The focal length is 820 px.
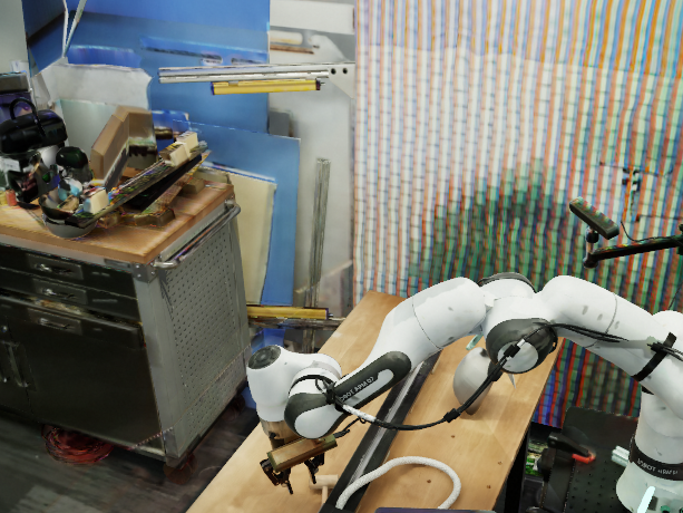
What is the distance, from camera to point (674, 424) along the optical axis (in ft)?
5.00

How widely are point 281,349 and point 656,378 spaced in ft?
2.23

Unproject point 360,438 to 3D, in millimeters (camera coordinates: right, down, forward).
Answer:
(45, 435, 1957)

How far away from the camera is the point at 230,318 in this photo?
9.400ft

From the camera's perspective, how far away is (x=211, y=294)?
2.71 metres

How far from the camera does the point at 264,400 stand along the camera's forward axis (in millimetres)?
1570

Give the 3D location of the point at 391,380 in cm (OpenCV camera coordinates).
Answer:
(8.9, 22.0, 145.6)

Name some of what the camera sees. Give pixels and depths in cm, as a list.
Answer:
- white rope (449, 502): 175.9 cm

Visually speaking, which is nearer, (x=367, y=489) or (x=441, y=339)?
(x=441, y=339)

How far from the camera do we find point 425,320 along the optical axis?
1443 millimetres

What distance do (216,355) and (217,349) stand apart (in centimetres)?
2.0

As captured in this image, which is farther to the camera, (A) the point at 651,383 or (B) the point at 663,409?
(B) the point at 663,409

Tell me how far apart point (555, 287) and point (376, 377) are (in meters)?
0.35

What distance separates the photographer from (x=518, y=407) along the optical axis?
2041mm

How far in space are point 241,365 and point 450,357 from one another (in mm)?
1037

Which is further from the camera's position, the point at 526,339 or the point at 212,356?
the point at 212,356

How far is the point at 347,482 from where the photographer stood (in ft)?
5.77

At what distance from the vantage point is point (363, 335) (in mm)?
2323
